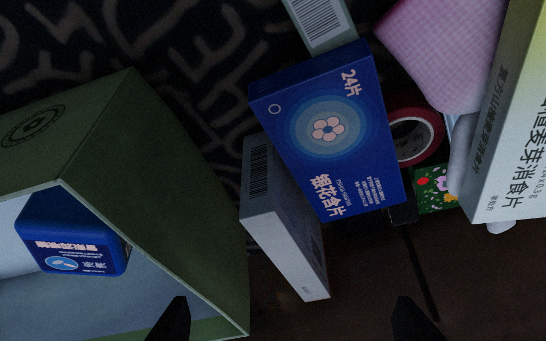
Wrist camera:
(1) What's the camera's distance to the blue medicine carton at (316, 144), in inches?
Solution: The distance between the lens and the blue medicine carton at (316, 144) is 6.6 in.
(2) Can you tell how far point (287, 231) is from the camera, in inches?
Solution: Point (287, 231) lies at roughly 7.0 in from the camera.
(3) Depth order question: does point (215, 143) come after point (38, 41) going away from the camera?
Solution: yes
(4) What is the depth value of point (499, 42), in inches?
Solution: The distance between the lens and point (499, 42) is 5.2 in.
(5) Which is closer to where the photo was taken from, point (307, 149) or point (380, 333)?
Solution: The nearer to the camera, of point (307, 149) and point (380, 333), is point (307, 149).
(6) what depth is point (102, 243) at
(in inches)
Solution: The distance between the lens and point (102, 243) is 7.6 in.
